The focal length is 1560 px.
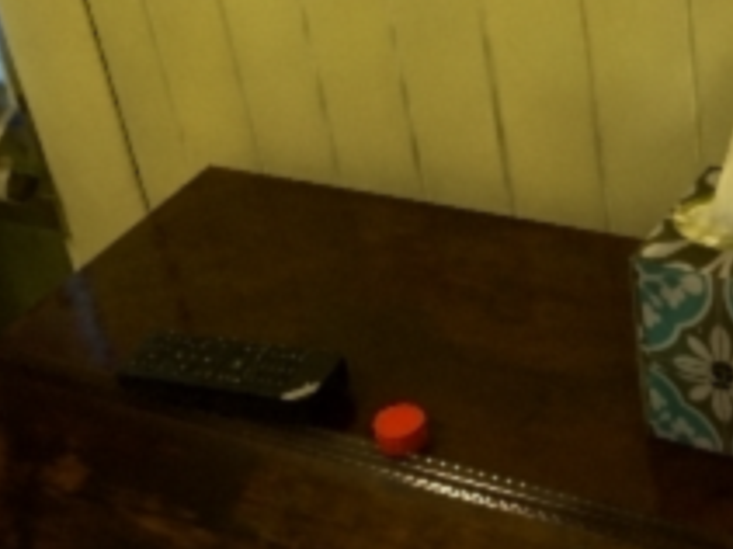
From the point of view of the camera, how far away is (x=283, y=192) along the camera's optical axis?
129.3 cm

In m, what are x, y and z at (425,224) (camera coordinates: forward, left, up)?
(1.209, -0.046, 0.039)

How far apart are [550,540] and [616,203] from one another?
0.334m

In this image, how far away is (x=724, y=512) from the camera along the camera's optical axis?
88.2cm

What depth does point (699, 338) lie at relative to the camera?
0.878 m

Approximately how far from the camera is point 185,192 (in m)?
1.324

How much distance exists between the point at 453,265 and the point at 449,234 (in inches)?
1.75

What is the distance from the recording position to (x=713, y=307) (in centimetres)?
86.2

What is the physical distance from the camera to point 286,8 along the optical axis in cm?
124.0

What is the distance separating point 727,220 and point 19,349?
1.795ft

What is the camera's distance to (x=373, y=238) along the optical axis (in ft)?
3.959

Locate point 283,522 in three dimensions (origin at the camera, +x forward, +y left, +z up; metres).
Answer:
(1.009, 0.052, -0.158)

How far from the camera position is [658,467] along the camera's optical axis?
36.42 inches

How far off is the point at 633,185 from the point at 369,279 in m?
0.207

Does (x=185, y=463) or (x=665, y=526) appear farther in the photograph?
(x=185, y=463)
